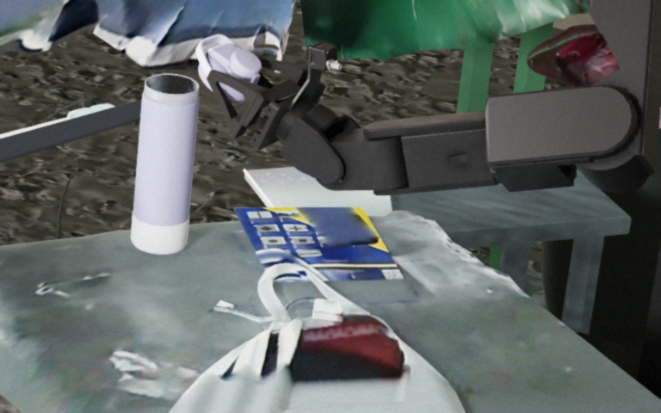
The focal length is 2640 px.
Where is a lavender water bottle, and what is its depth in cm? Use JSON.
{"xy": [157, 224], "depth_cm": 315.3}
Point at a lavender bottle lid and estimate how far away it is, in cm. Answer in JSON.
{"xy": [220, 59], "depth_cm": 304.4}
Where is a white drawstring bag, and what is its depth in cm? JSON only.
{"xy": [323, 348], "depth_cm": 297.4}
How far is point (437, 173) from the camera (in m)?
2.94
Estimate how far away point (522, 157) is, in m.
2.86
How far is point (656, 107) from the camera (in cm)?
289.4
